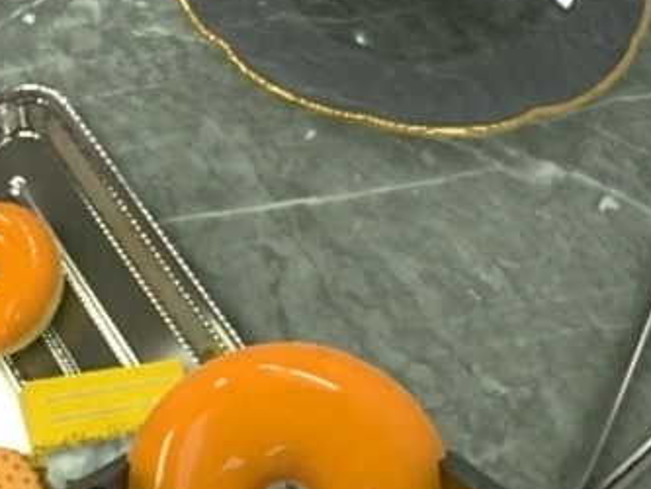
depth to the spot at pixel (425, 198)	0.307 meters.
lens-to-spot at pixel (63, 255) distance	0.298 meters.
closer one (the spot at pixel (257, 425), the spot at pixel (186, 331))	The spot at pixel (257, 425).
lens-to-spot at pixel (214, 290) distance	0.293 meters.
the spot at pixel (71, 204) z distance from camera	0.308 meters.
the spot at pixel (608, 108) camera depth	0.325 meters.
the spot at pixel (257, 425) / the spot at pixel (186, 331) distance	0.160 meters.
